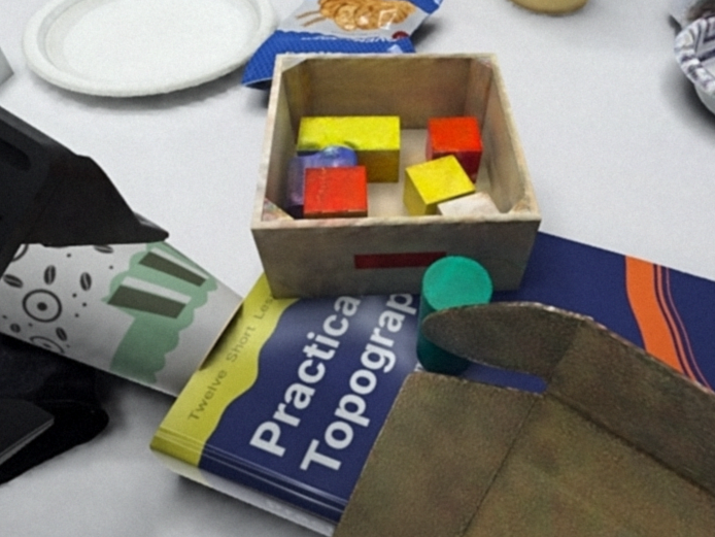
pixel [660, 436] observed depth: 13.3cm
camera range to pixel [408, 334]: 27.8cm
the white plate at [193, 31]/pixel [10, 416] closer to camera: pixel [10, 416]
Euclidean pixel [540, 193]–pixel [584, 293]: 12.6cm
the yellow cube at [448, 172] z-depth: 29.7cm
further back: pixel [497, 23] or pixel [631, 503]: pixel [497, 23]
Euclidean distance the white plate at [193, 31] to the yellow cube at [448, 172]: 34.8cm
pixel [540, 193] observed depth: 39.0cm
